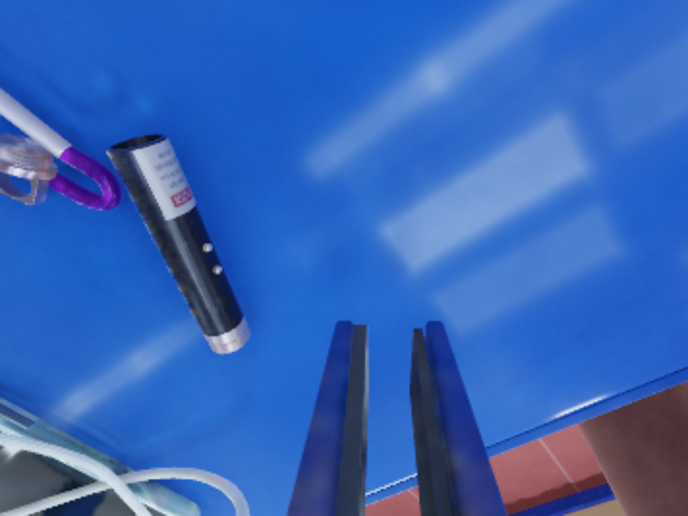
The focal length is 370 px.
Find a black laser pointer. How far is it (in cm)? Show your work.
Position in the image: (215, 314)
Opposite edges: (133, 137), (243, 345)
Apparent span = sqrt((243 - 133)^2 + (345 - 137)^2) = 235 px
True span: about 6.3 cm
Distance from the camera = focal length * true span / apparent span = 370 * 6.3 / 235 = 9.9 cm
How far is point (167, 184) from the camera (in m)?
0.086
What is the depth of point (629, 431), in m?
0.315
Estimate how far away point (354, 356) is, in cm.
7.3
